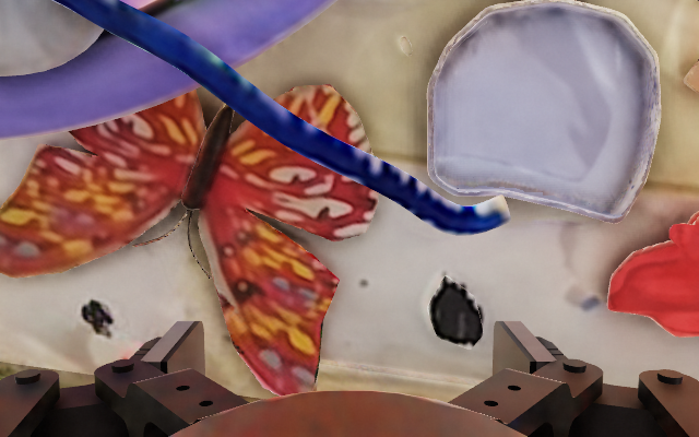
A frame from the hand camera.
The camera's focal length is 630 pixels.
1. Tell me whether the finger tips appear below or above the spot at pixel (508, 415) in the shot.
Above
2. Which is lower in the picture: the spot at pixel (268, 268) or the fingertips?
The fingertips
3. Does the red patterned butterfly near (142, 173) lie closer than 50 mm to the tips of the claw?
Nope
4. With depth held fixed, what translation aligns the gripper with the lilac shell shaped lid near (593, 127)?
95 mm to the right, 67 mm up
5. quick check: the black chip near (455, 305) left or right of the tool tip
Right
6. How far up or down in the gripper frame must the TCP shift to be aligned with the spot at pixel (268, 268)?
9 mm up
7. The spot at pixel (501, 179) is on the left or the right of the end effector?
Right
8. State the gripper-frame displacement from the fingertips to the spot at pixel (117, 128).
95 mm to the left, 67 mm up, 75 mm forward
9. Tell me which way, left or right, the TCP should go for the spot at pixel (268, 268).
Left
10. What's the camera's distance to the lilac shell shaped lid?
247 mm
